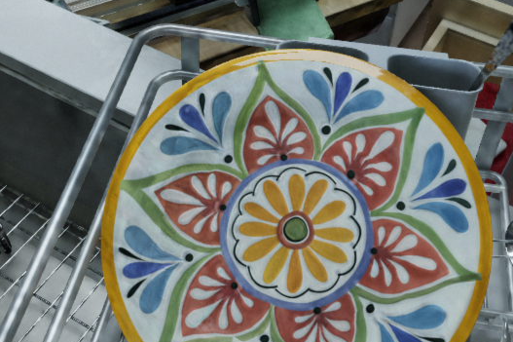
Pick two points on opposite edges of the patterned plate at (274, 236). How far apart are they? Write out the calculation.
Real size: about 26.4 cm
Edge pixels: (102, 218), (490, 218)
Apparent size = 490 - 102 = 388 px
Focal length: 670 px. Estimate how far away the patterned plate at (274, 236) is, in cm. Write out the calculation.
Distance from the camera = focal length * real size / apparent size = 670 * 26.4 / 388 = 45.6 cm
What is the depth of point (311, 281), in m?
0.453
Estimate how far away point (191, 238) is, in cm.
46.0
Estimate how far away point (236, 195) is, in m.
0.469
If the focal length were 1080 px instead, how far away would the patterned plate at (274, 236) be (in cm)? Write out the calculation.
Distance from the camera = focal length * real size / apparent size = 1080 * 26.4 / 388 = 73.5 cm
